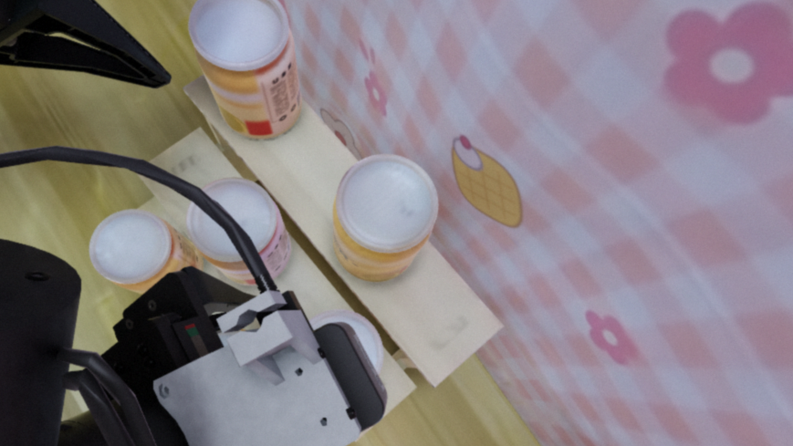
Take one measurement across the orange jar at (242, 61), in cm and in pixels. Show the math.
True span ≈ 6.0 cm
Edges: (203, 73), (294, 47)
Apparent span = √((294 - 203)² + (73 - 47)²) = 95 px
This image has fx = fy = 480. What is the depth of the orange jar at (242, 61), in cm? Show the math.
Depth = focal length · true span / apparent span = 480 · 6.0 / 95 = 30.3 cm
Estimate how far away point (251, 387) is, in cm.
17.5
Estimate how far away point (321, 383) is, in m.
0.174
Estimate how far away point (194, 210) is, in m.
0.326
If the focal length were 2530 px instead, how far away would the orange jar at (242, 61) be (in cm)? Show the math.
Depth = focal length · true span / apparent span = 2530 · 6.0 / 95 = 159.8 cm
